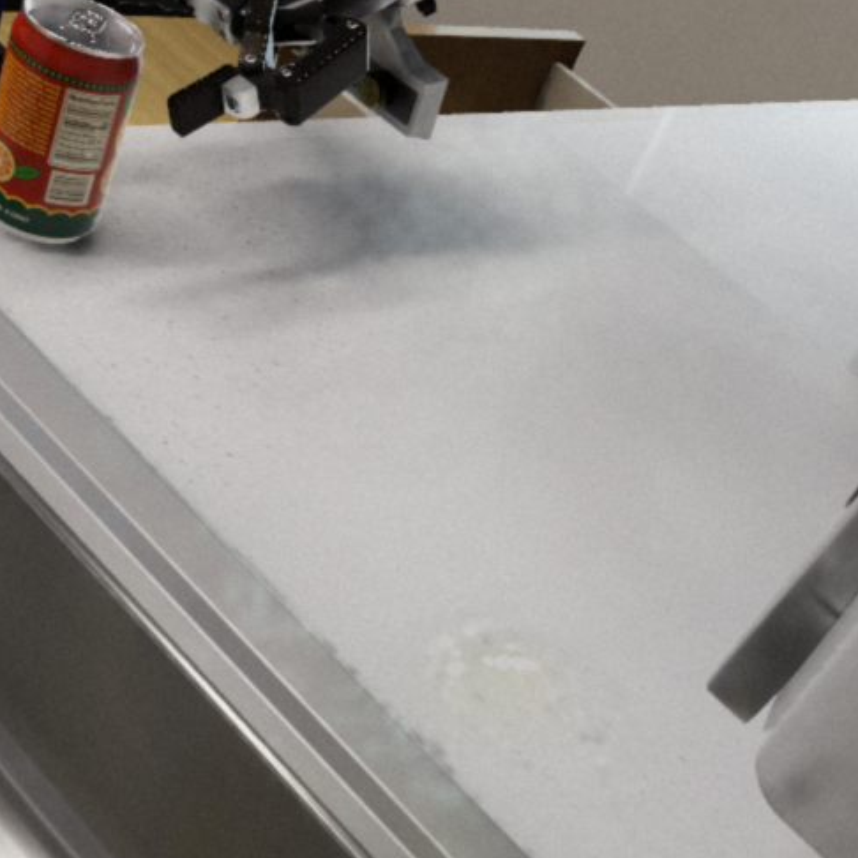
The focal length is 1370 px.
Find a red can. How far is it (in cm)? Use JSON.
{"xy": [92, 73], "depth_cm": 61.2}
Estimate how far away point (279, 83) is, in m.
0.646
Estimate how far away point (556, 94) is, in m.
1.448
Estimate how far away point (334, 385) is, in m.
0.684
